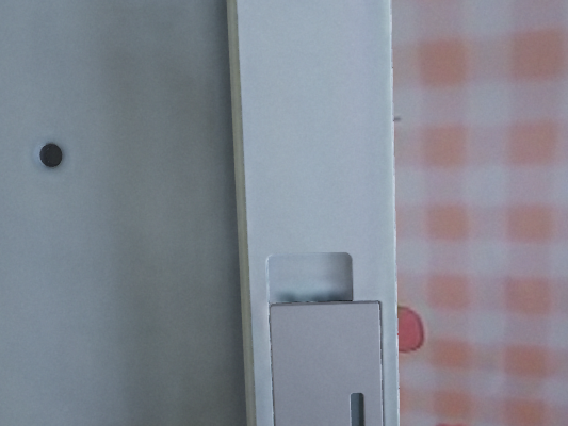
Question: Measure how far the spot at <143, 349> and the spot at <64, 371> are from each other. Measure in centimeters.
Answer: Around 1.5cm

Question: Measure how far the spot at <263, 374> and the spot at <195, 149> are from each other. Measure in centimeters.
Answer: Around 3.8cm

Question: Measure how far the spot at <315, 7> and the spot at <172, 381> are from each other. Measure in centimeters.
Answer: Around 6.6cm

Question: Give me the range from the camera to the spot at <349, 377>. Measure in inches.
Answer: Around 3.0in

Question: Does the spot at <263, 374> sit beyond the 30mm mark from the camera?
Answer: Yep

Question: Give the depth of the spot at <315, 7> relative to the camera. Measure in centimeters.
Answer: Around 7.1cm

